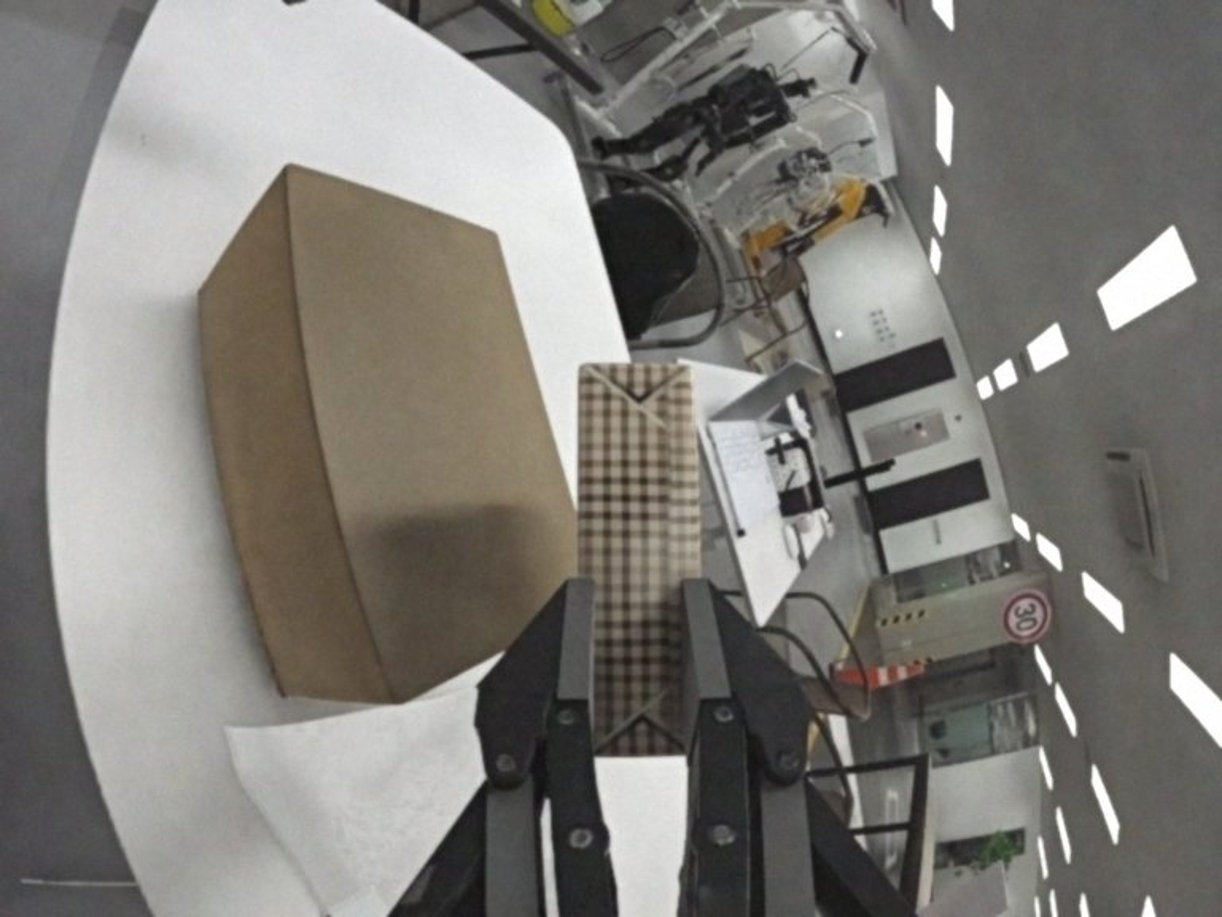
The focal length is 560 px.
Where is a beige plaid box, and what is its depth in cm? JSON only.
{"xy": [662, 516], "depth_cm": 13.4}
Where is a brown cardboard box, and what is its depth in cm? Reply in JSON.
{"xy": [444, 561], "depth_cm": 20.8}
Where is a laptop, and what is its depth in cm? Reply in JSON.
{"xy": [739, 446], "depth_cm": 127.9}
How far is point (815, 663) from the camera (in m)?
1.65
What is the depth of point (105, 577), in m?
0.17
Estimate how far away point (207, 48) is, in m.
0.25
